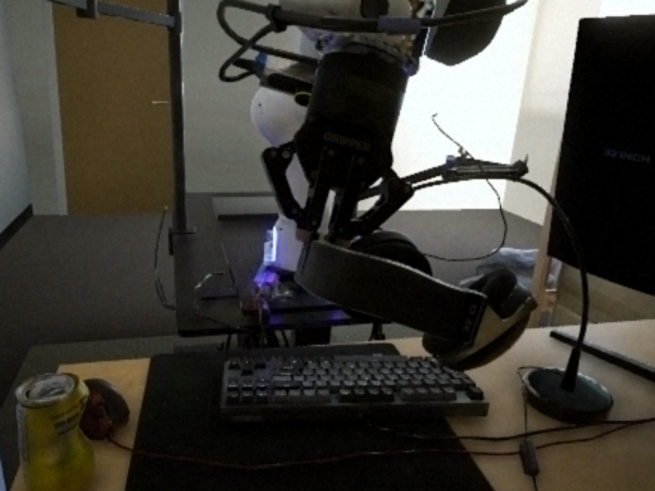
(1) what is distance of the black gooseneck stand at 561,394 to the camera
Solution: approximately 74.8 centimeters
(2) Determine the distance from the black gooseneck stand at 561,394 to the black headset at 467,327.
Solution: approximately 46.7 centimeters
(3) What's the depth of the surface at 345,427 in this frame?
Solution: approximately 67.4 centimeters
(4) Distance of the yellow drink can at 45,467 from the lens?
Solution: approximately 50.6 centimeters
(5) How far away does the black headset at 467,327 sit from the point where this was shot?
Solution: approximately 37.3 centimeters
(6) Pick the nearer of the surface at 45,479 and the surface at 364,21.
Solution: the surface at 364,21
